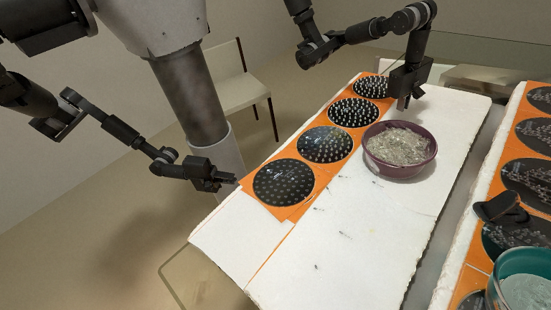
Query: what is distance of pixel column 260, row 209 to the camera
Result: About 72.4 cm
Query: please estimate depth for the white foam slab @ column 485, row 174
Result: About 67.2 cm
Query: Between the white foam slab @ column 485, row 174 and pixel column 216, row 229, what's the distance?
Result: About 72.5 cm
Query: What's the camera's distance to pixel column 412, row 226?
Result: About 62.4 cm
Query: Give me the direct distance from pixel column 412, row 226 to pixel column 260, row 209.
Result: About 39.0 cm
